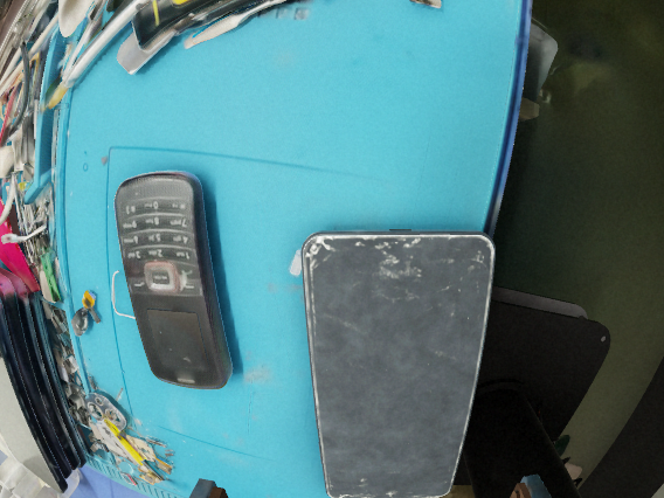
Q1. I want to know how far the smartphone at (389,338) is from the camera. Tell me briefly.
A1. Looks like 134 millimetres.

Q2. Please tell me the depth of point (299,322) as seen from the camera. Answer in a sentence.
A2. It's about 147 millimetres away.

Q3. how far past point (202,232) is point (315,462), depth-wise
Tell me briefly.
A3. by 37 millimetres

